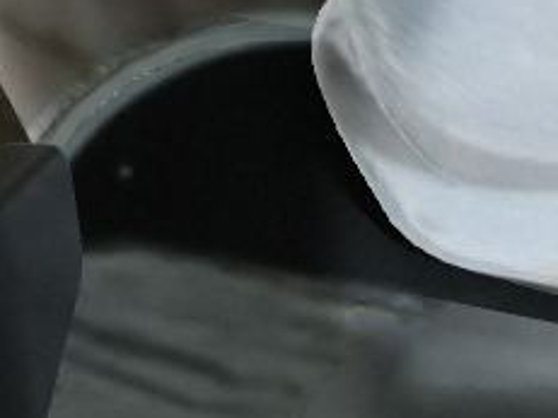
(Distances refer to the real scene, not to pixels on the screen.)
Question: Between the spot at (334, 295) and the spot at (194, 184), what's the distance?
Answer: Approximately 2.5 cm

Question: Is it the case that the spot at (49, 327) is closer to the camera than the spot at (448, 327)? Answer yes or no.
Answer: Yes

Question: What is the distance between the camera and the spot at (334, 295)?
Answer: Approximately 21.4 cm

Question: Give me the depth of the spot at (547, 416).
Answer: Approximately 20.5 cm

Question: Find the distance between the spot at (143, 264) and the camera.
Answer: Approximately 21.9 cm

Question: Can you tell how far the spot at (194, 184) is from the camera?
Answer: Approximately 22.2 cm

